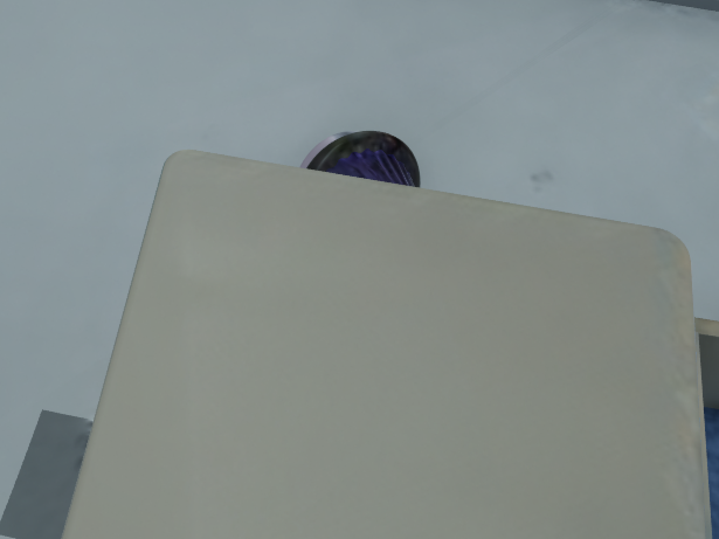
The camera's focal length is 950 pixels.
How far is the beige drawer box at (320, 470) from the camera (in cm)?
22.3
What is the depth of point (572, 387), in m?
0.24
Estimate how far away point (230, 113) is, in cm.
40.7
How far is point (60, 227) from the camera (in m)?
0.37
